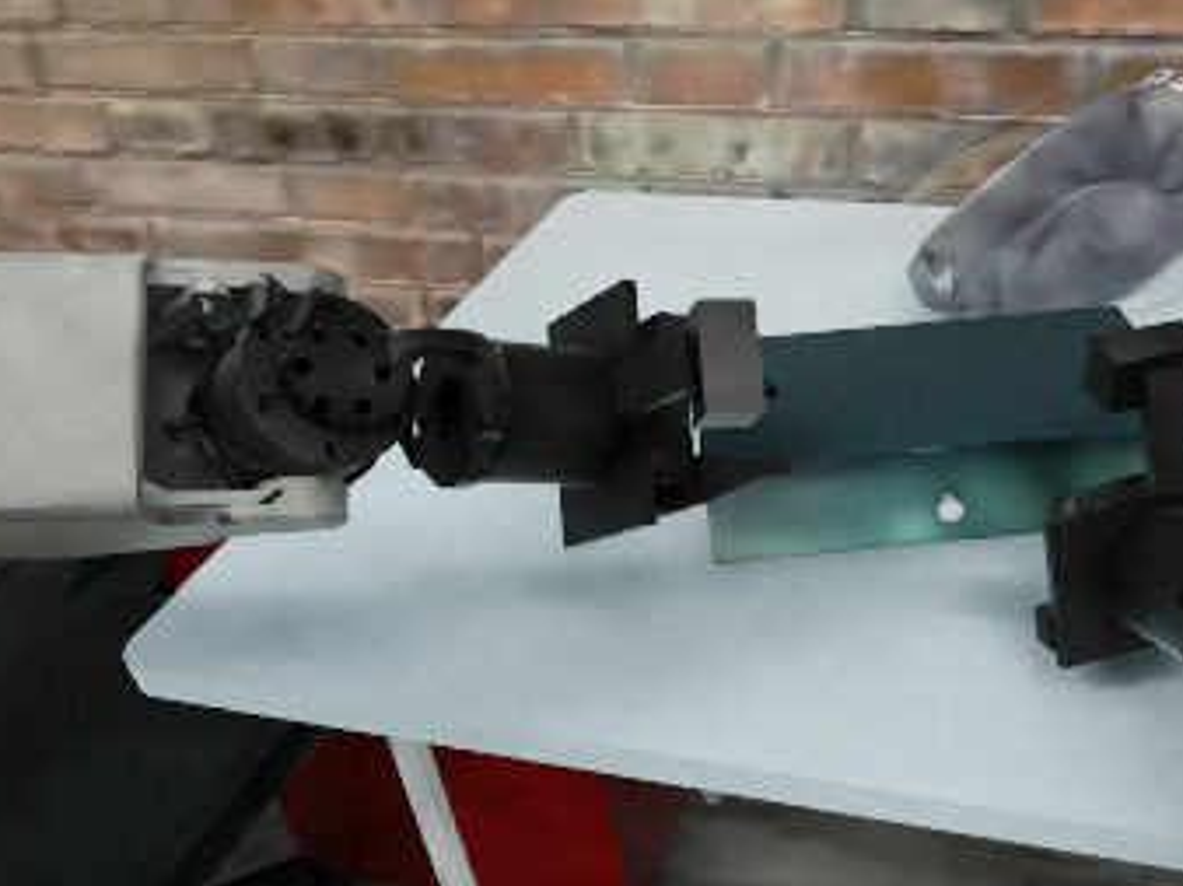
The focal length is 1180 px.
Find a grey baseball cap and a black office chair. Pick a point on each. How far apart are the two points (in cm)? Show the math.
Grey baseball cap: at (1153, 190), depth ≈ 76.4 cm
Black office chair: at (43, 880), depth ≈ 84.1 cm
Offset across the image ≈ 90.1 cm
Depth offset = 84.1 − 76.4 = 7.7 cm
Distance = √(offset across the image² + depth offset²) = √(90.1² + 7.7²) = 90.4 cm
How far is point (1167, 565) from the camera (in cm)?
45.7
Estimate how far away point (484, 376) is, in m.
0.426
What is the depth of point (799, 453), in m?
0.558
